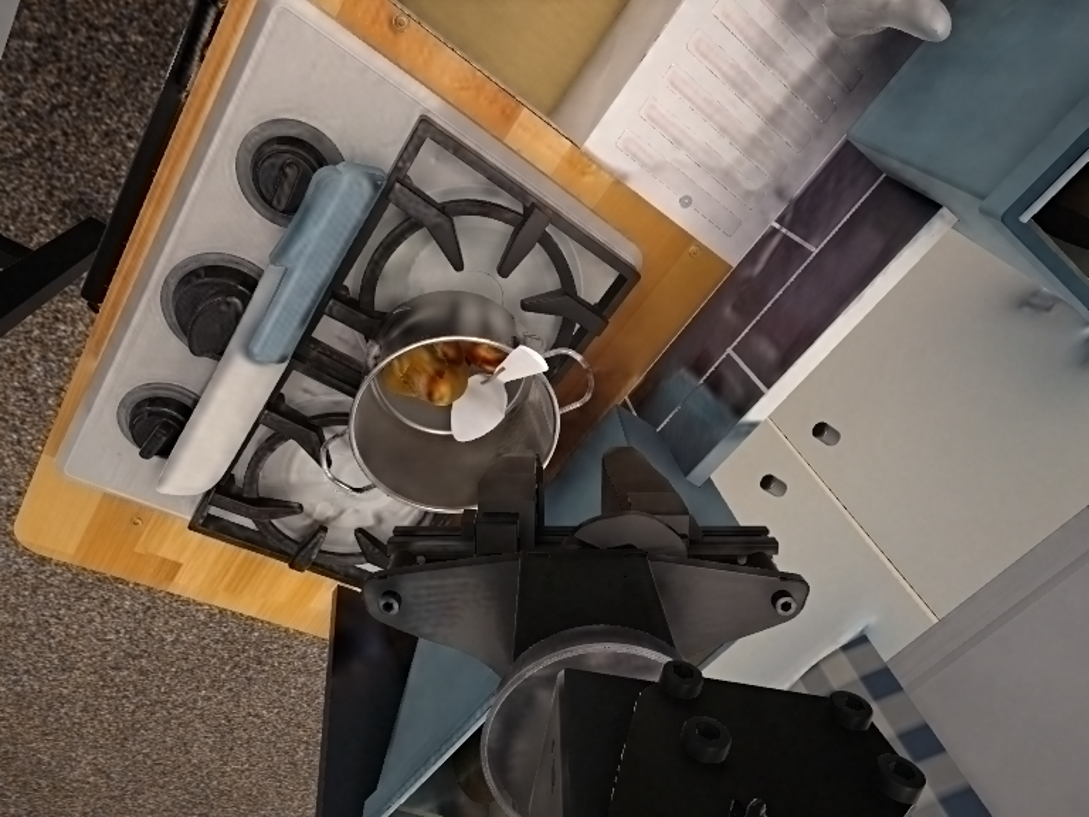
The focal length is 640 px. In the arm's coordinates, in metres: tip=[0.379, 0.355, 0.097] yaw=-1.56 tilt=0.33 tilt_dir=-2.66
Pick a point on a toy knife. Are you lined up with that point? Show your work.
Toy knife: pixel (325, 213)
Where the gripper would land: (536, 372)
Offset right in the picture ≈ -0.086 m
Offset up in the picture ≈ 0.056 m
Picture right, in the arm's axes = (cos(yaw), sin(yaw)) = (cos(-1.56), sin(-1.56)) = (0.011, -1.000)
Picture up, in the arm's axes = (-sin(yaw), cos(yaw)) = (1.000, 0.011)
Move = offset right × picture right + offset up × picture up = -0.086 × (0.011, -1.000) + 0.056 × (1.000, 0.011) = (0.055, 0.087) m
Goal = tip + move = (0.379, 0.355) + (0.055, 0.087) = (0.434, 0.442) m
Distance to move = √(0.055² + 0.087²) = 0.103 m
Lined up (within 0.02 m)? 0.103 ≥ 0.02, so no
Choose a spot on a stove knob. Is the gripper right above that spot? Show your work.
Stove knob: pixel (292, 156)
Where the gripper would land: (536, 372)
Offset right in the picture ≈ -0.097 m
Offset up in the picture ≈ 0.078 m
Picture right, in the arm's axes = (cos(yaw), sin(yaw)) = (cos(-1.56), sin(-1.56)) = (0.011, -1.000)
Picture up, in the arm's axes = (-sin(yaw), cos(yaw)) = (1.000, 0.011)
Move = offset right × picture right + offset up × picture up = -0.097 × (0.011, -1.000) + 0.078 × (1.000, 0.011) = (0.077, 0.098) m
Goal = tip + move = (0.379, 0.355) + (0.077, 0.098) = (0.456, 0.453) m
Distance to move = √(0.077² + 0.098²) = 0.125 m
Lined up (within 0.02 m)? 0.125 ≥ 0.02, so no
